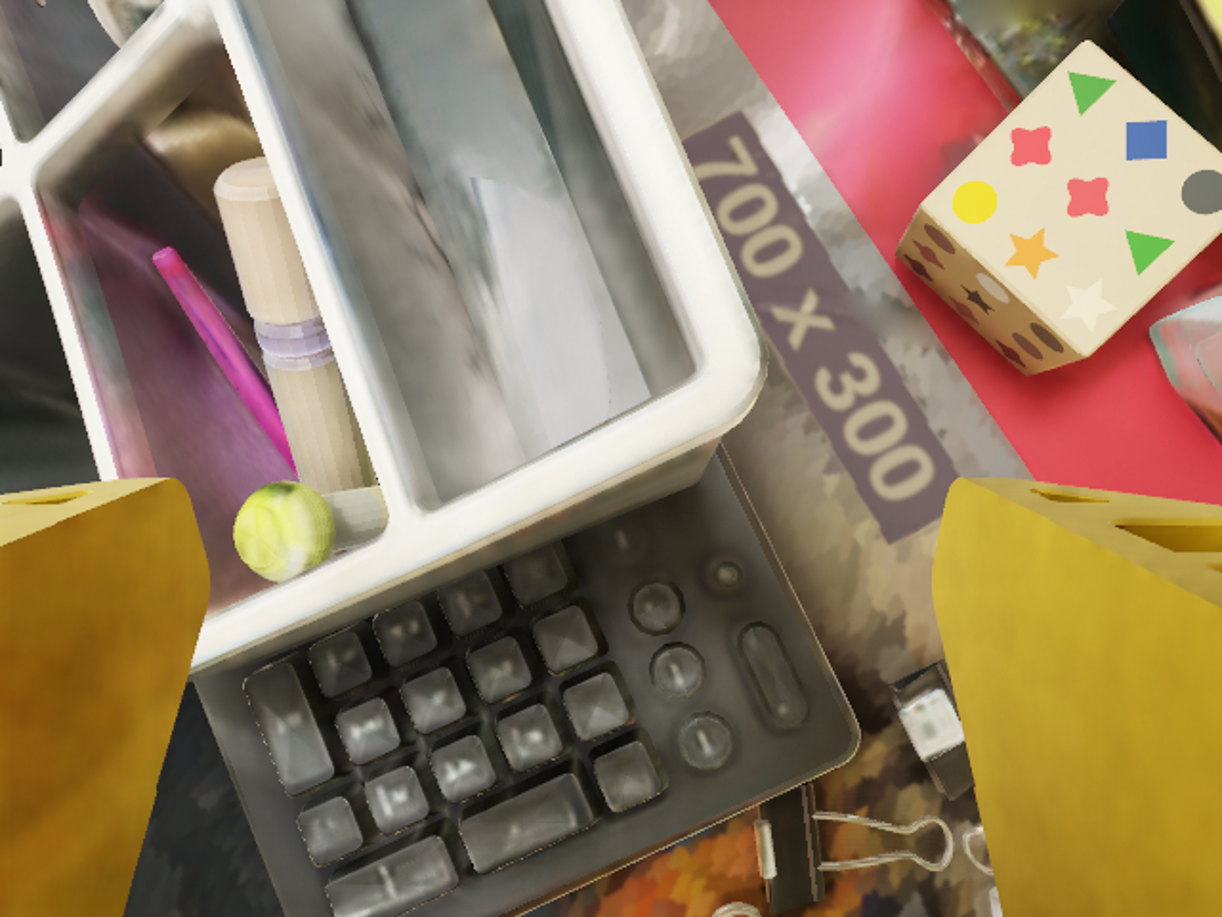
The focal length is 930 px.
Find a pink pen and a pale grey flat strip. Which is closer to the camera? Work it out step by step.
Pink pen: pixel (222, 333), depth: about 20.6 cm
Pale grey flat strip: pixel (535, 249), depth: about 25.3 cm
Comparison: 20.6 < 25.3
Closer to the camera: pink pen
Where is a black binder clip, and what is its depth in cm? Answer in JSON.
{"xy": [778, 839], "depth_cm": 25.4}
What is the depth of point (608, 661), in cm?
25.3
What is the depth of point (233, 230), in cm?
17.3
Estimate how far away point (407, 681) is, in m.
0.248
